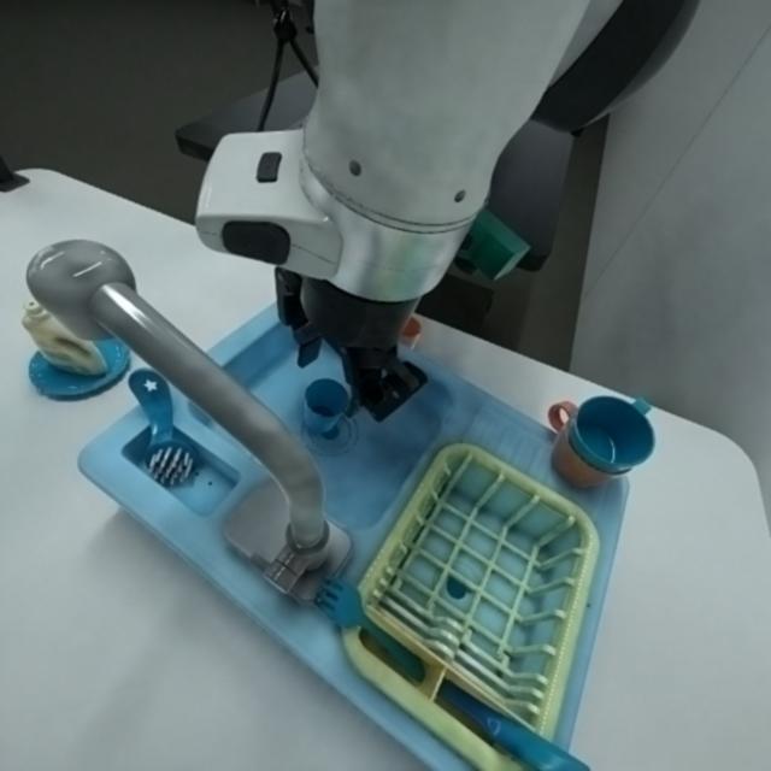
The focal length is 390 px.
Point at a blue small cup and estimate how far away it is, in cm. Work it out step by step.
Position in the image: (328, 400)
Endpoints: (326, 378), (326, 430)
Span in pixels = 430 - 378 = 52 px
Actual span ≈ 5.4 cm
Distance from the camera = focal length * actual span / span in pixels = 390 * 5.4 / 52 = 40.5 cm
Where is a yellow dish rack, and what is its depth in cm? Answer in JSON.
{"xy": [393, 684], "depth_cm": 23.3}
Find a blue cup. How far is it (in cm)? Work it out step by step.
Position in the image: (605, 442)
Endpoints: (611, 396), (611, 471)
Span in pixels = 471 - 396 = 75 px
Actual span ≈ 5.9 cm
Distance from the camera = focal length * actual span / span in pixels = 390 * 5.9 / 75 = 30.7 cm
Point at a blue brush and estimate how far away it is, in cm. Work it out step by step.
Position in the image: (171, 453)
Endpoints: (133, 371), (182, 481)
Span in pixels = sqrt((182 - 133)^2 + (481 - 371)^2) = 120 px
Actual span ≈ 9.6 cm
Distance from the camera = focal length * actual span / span in pixels = 390 * 9.6 / 120 = 31.2 cm
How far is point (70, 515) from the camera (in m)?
0.360
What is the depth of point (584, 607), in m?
0.272
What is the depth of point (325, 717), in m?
0.301
